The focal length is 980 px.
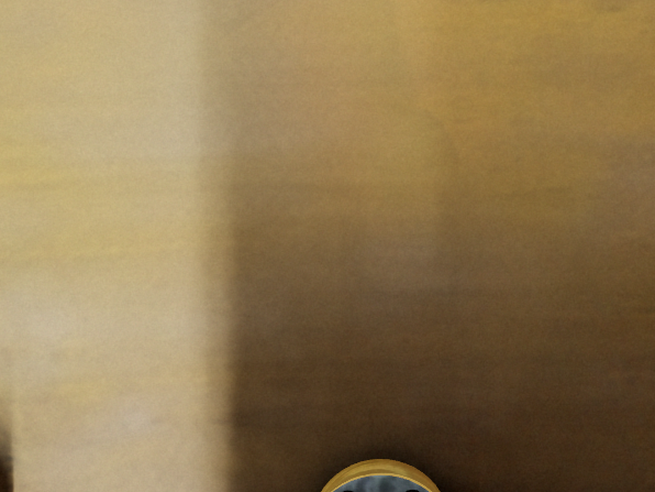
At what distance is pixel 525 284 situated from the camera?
0.163 metres

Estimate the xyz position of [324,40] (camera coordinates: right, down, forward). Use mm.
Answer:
(0, -35, 165)

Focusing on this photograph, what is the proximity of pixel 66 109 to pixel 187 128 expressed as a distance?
0.068 ft

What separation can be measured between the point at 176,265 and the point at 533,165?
6.2 cm

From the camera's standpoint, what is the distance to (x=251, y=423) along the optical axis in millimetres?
164

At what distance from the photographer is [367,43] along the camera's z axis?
0.164m

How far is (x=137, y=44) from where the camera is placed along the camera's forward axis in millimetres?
166

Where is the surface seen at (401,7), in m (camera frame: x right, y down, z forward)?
(0.012, -0.040, 0.164)

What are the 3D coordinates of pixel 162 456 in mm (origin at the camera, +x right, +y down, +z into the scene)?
(-28, 35, 165)

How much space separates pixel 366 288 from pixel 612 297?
4.1 cm

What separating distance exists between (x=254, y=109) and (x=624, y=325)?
0.072 metres

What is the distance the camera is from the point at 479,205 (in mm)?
163

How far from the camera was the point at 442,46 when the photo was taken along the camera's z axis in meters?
0.164

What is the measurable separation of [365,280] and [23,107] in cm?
6.5

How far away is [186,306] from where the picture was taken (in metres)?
0.165

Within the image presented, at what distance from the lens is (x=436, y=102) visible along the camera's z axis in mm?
164

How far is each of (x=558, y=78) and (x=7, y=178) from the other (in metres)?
0.094

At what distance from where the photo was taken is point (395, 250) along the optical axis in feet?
0.537
